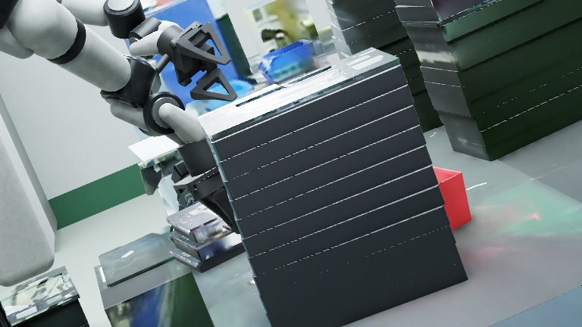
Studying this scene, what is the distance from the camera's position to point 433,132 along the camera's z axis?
7.819 feet

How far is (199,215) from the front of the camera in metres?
2.147

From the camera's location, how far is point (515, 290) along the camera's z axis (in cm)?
155.6

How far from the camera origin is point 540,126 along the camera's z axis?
2.096m

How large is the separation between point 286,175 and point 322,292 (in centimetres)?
15.1

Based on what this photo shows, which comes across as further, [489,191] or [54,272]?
[54,272]

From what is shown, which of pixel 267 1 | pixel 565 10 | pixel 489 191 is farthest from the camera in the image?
pixel 267 1

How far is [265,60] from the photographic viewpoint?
342.9 centimetres

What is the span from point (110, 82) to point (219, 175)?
0.200 metres

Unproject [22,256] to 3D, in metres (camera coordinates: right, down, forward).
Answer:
(-0.389, 0.135, 1.948)

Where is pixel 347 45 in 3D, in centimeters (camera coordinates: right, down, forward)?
(9.9, -20.7, 236.8)

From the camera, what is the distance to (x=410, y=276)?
5.381 feet

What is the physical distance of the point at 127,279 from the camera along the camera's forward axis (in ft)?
8.019

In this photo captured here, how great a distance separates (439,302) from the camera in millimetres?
1609

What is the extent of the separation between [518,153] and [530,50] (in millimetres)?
160

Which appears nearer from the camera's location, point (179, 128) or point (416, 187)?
point (416, 187)

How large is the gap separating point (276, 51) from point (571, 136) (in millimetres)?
1476

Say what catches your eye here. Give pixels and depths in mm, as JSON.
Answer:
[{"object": "dark grey slab", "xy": [283, 194], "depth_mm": 1623}, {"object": "blue bin", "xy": [282, 60], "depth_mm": 3336}]
